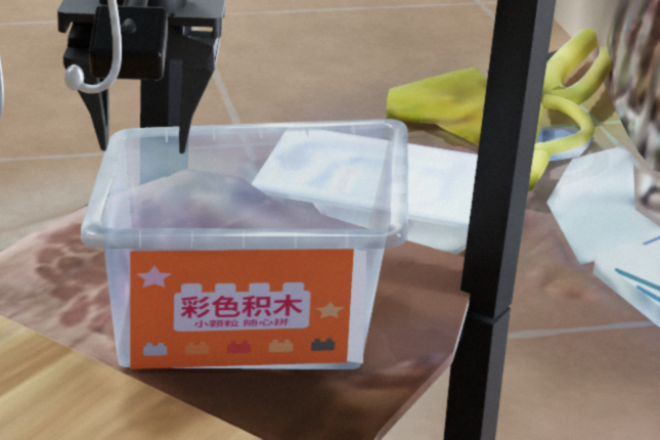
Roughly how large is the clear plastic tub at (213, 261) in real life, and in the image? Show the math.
Real size ≈ 19.9 cm
Edge pixels: (84, 244), (403, 244)
Size in pixels = 403 − 84 = 319 px
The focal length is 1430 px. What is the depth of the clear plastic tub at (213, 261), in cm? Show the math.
Distance = focal length × real size ÷ size in pixels = 1430 × 19.9 ÷ 319 = 89.2 cm
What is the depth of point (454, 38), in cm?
275.4
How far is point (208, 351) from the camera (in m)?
0.948
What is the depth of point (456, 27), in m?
2.810
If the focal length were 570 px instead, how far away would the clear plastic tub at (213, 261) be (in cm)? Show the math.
Distance = focal length × real size ÷ size in pixels = 570 × 19.9 ÷ 319 = 35.6 cm
